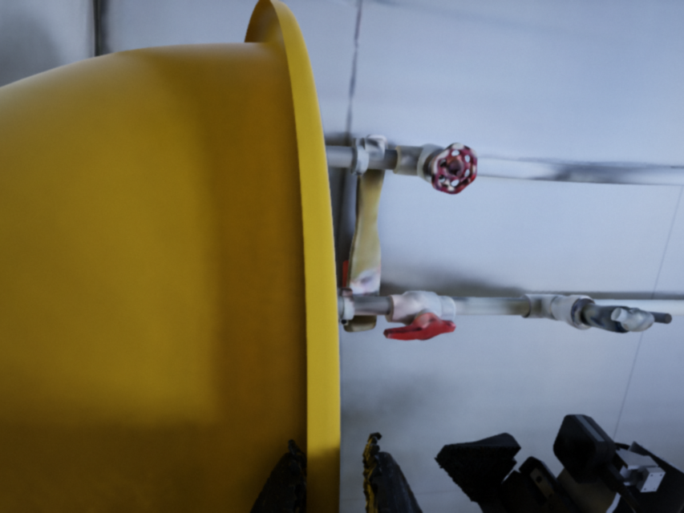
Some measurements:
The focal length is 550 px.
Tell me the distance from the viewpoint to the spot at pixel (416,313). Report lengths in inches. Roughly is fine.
The spot at pixel (416,313) sits about 23 inches away.
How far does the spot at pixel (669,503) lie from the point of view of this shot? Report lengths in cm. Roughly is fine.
Its depth is about 47 centimeters.
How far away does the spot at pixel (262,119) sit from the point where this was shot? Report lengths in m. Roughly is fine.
0.15 meters or so.
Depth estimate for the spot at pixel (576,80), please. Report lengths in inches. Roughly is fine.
Roughly 25 inches.
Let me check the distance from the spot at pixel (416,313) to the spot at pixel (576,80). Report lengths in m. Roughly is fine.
Close to 0.32 meters.
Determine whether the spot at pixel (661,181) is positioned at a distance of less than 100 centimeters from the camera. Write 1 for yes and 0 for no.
1
